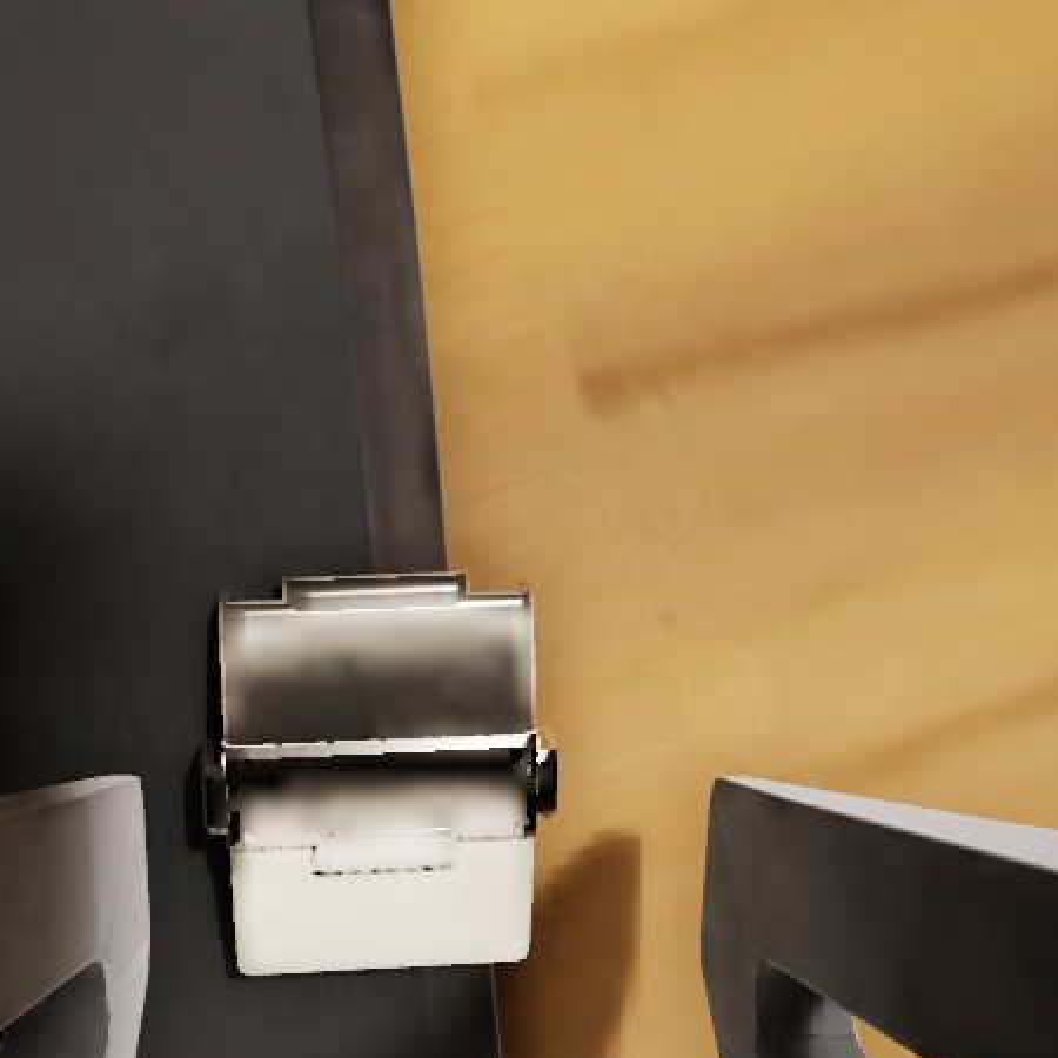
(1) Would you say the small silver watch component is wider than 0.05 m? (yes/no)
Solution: No
